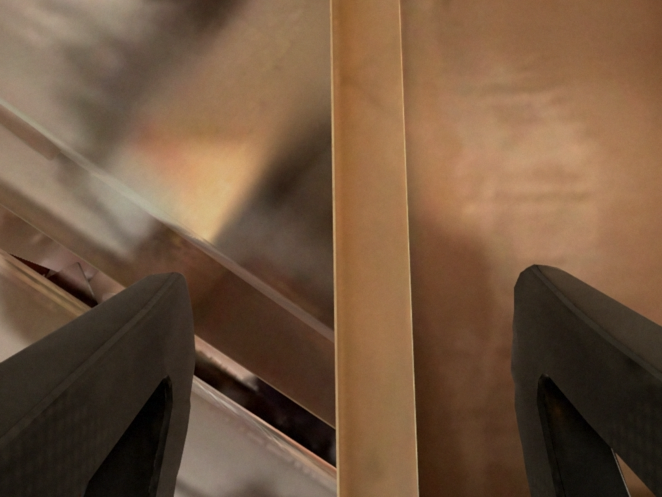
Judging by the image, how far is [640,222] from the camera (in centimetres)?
15.5

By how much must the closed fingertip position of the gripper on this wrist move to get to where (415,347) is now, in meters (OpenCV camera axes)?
(0.017, 0.015, 0.060)

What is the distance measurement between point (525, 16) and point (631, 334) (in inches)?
5.00

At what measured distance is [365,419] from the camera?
108 mm

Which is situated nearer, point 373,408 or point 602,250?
point 373,408

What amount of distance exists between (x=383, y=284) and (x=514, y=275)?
53 mm

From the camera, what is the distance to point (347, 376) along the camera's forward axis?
110mm

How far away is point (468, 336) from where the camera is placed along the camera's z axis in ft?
0.492

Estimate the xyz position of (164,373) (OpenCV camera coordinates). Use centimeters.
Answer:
(-1.9, 1.4, 7.4)

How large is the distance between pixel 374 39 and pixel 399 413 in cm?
6.9

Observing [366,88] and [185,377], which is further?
[366,88]

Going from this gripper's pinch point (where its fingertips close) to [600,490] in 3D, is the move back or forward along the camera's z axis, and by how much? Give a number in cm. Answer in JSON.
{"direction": "back", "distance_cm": 1.7}

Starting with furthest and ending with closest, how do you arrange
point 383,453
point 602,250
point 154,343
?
1. point 602,250
2. point 383,453
3. point 154,343

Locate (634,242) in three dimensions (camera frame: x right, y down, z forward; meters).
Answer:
(0.073, -0.001, 0.154)

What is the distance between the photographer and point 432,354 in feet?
0.489

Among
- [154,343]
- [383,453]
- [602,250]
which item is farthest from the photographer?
[602,250]

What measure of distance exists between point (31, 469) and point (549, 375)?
0.054m

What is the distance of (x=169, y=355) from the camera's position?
0.076 meters

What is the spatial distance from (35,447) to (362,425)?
0.232 feet

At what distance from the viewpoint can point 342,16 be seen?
0.123 metres

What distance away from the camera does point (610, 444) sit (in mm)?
59

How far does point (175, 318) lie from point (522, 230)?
0.101 m

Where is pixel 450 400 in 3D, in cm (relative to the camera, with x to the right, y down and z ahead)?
(2.7, 3.5, 14.7)

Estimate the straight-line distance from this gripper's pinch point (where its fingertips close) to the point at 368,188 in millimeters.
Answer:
33

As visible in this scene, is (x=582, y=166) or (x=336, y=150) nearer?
(x=336, y=150)

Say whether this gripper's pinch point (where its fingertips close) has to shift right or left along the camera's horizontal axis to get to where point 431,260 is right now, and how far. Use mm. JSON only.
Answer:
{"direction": "right", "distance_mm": 21}

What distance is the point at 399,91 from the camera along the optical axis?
0.120 meters
